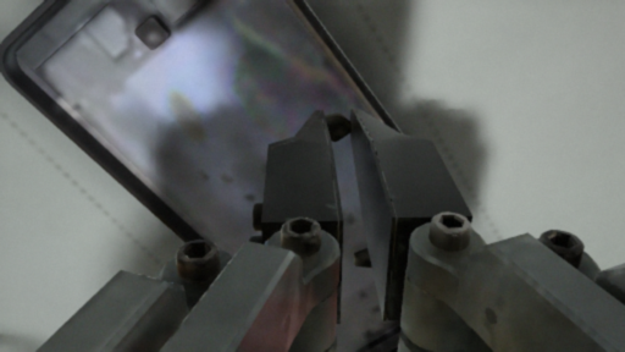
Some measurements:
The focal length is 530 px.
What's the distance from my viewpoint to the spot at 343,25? approximately 0.138 metres
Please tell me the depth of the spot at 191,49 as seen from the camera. approximately 0.138 metres
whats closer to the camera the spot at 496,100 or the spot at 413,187 the spot at 413,187
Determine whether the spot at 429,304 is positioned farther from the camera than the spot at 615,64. no
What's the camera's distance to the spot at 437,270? approximately 0.066 metres
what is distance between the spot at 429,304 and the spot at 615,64 approximately 0.113 metres
